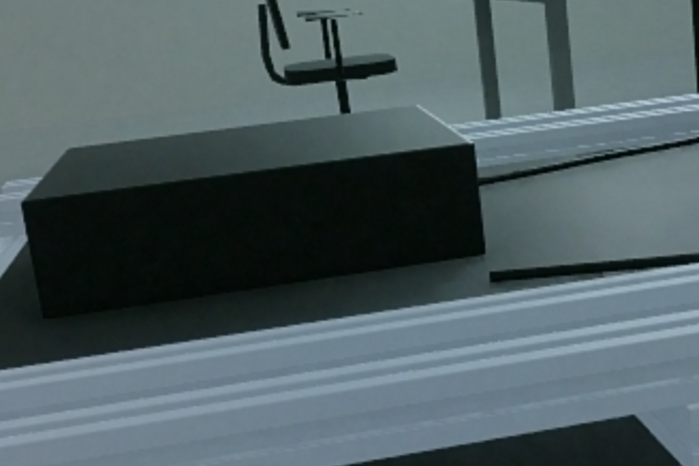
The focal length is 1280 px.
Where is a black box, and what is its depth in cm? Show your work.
Position in the image: (266, 214)
Opposite edges: (27, 238), (476, 172)
Size in pixels = √((476 − 27)² + (238 − 172)²) = 454 px
Real size ≈ 25.7 cm
Distance = focal length × real size / size in pixels = 1280 × 25.7 / 454 = 72.5 cm
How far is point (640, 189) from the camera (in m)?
0.926
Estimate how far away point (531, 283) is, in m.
0.701
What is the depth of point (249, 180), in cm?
73.4
